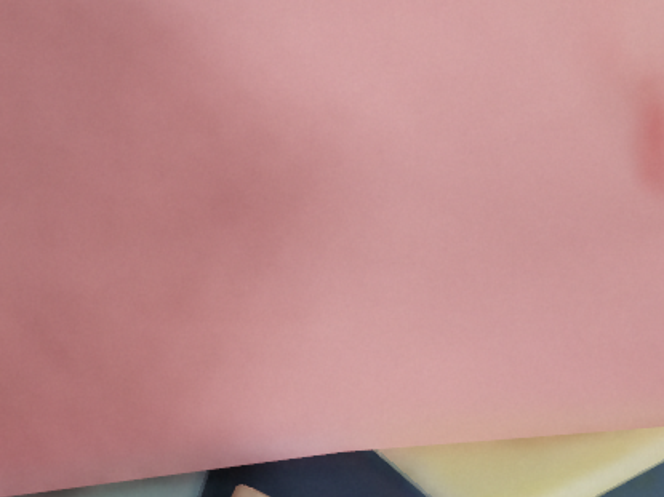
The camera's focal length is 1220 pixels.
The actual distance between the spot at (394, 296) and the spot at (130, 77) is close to 0.052 m.
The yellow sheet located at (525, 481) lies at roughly 0.179 m from the camera.
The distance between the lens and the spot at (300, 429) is 0.177 m.
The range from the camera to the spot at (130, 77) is 0.186 m.
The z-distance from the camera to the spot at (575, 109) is 0.190 m.
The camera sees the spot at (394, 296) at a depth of 0.182 m.
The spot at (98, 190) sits 0.181 m from the camera.
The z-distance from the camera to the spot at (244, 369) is 0.178 m.
